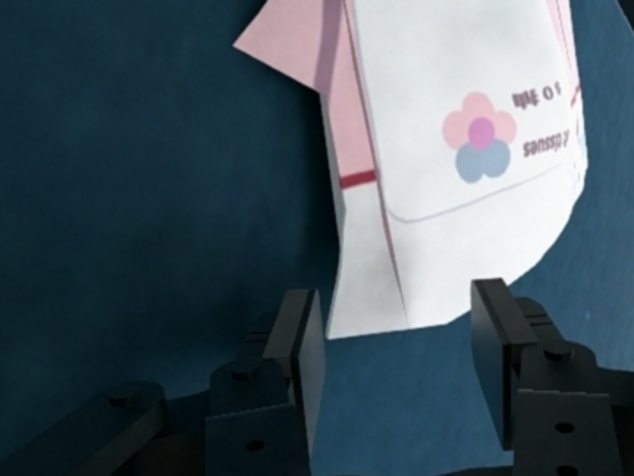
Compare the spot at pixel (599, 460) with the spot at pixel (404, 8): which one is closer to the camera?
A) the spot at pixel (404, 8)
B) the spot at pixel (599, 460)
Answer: B
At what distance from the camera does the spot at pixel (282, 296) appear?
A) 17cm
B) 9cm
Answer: A
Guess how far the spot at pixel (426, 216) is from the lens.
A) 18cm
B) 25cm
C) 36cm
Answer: A
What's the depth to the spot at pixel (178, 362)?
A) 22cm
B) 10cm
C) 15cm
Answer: C
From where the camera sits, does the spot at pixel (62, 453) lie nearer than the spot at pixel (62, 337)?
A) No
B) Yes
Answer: B
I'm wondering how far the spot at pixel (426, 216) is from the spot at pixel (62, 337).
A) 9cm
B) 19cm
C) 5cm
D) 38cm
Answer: A
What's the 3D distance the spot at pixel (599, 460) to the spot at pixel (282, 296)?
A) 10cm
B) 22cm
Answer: A
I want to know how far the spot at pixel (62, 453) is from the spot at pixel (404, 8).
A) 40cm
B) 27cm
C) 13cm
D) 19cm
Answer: C
